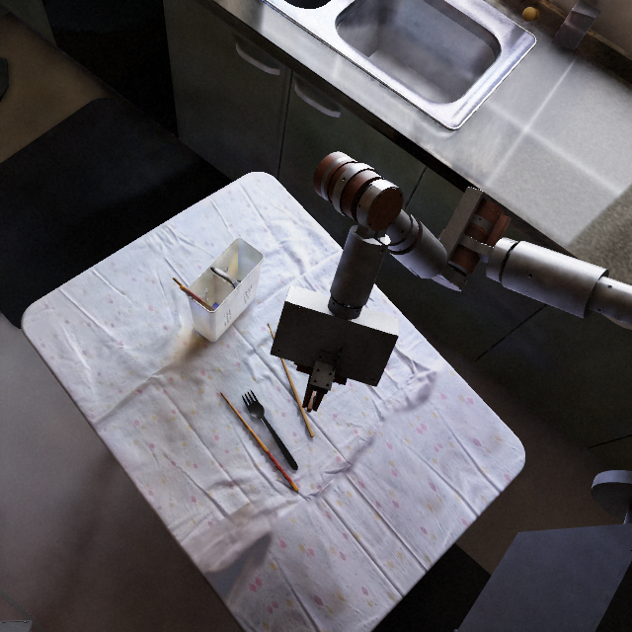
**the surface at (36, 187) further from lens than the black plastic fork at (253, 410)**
Yes

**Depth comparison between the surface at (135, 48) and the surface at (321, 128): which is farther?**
Looks like the surface at (135, 48).

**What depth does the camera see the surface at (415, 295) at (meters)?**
It's about 1.78 m away.

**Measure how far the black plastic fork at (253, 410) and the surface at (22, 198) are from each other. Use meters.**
That's roughly 1.42 m.

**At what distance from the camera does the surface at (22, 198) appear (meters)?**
Close to 1.99 m.

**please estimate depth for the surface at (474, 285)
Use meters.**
The depth is 1.56 m.

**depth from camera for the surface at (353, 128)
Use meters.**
Roughly 1.41 m from the viewpoint.

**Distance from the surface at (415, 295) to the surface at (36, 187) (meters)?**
They're about 1.39 m apart.

